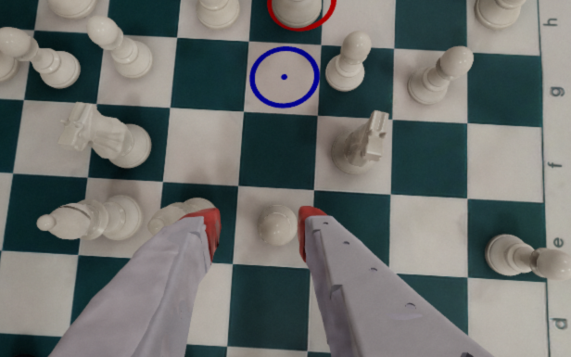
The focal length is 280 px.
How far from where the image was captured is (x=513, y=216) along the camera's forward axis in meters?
0.138

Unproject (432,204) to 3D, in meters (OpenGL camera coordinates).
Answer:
(0.073, -0.013, -0.139)

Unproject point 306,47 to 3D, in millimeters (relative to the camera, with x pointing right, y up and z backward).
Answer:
(11, 69, -147)

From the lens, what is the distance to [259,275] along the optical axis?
0.135 m

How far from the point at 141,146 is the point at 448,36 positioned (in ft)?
0.551

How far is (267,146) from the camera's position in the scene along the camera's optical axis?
5.58 inches

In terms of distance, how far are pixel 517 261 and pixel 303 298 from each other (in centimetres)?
9.7

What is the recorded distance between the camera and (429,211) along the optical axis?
13.8cm

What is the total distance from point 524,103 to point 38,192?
25.2cm

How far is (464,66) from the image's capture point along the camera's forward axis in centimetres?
11.4

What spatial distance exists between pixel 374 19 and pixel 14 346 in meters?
0.242

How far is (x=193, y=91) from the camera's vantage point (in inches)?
5.69

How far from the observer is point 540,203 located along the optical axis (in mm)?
139

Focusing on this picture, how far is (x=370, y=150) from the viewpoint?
10.2cm
